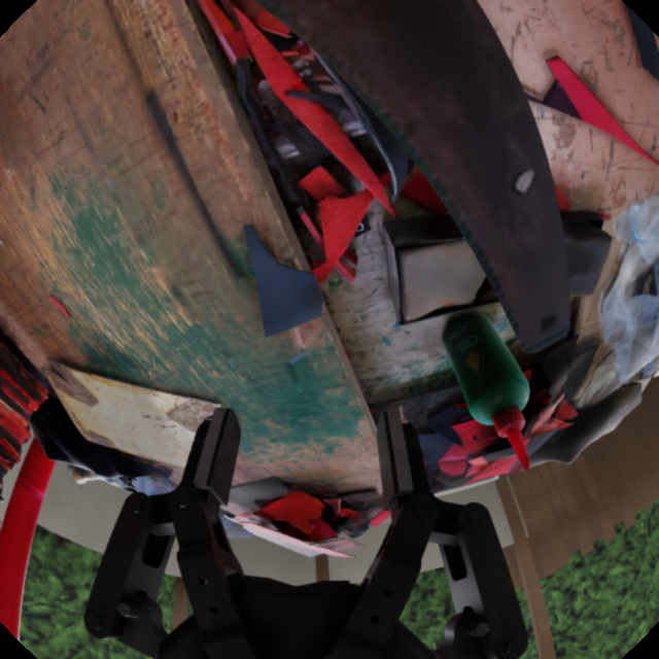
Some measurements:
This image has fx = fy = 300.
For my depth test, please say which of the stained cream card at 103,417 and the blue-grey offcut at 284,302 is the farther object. The stained cream card is farther.
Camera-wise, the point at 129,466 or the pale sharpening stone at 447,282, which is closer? The pale sharpening stone at 447,282 is closer to the camera.
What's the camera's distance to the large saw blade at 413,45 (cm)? Somewhere near 6.3 centimeters.
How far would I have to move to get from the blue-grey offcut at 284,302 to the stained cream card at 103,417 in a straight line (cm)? About 27.5 centimeters apart.
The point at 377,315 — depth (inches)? I'd estimate 9.9 inches.
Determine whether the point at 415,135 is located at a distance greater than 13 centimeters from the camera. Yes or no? no
